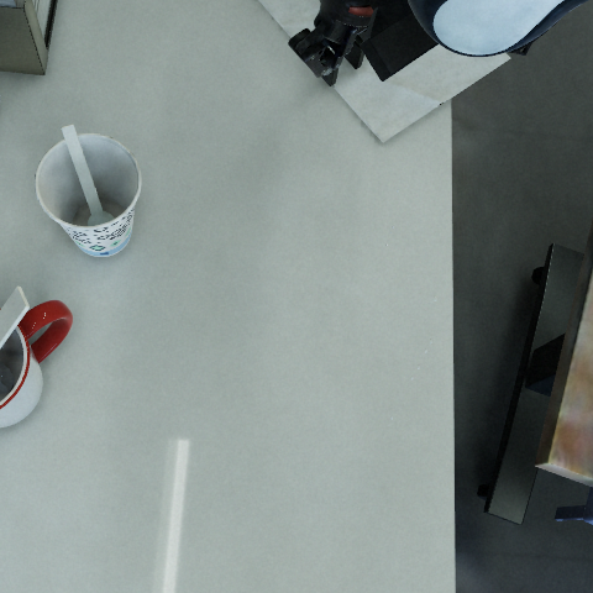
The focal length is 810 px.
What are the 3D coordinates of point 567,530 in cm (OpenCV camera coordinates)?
(52.5, 45.4, 161.7)

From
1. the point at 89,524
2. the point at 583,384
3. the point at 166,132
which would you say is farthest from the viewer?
the point at 583,384

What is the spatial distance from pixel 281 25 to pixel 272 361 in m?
0.368

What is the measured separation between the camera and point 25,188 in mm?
776

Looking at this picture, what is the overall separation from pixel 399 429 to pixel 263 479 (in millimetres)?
134

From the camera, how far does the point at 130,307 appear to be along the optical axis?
0.756m

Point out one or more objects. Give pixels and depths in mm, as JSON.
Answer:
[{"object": "white mug", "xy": [59, 321], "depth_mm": 695}, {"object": "white utensil", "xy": [75, 143], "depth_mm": 675}]

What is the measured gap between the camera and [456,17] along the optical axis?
0.537 metres

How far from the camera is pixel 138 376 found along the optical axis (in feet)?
2.424

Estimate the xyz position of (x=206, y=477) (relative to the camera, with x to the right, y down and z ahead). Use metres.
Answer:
(-0.080, 0.160, 0.721)

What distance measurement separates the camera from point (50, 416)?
719mm

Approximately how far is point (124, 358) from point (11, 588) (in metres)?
0.213

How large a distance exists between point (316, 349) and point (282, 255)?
0.098m

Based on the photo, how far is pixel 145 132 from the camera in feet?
2.654

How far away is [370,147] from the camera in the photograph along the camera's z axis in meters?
0.835

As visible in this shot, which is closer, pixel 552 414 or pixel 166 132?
pixel 166 132

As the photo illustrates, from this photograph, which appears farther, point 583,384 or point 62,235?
point 583,384

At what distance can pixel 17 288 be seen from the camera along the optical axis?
2.020 ft
